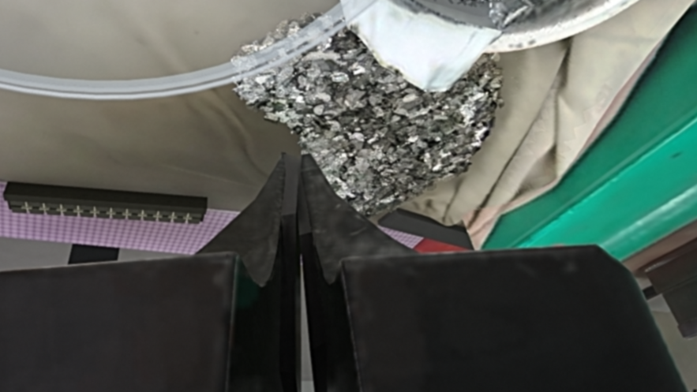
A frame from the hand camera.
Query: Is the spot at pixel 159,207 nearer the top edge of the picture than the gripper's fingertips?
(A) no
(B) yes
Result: (A)
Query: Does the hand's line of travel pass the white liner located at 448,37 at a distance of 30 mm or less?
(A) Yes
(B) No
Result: (B)
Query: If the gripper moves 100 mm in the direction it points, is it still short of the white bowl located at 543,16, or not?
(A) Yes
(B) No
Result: (B)
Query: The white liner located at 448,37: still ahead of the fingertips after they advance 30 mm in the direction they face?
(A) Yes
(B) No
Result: (A)
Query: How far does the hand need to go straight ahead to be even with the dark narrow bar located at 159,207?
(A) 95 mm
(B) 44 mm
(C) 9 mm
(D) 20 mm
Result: (B)
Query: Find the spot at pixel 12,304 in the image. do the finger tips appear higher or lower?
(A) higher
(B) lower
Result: (A)
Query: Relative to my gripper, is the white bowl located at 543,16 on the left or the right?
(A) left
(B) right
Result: (B)
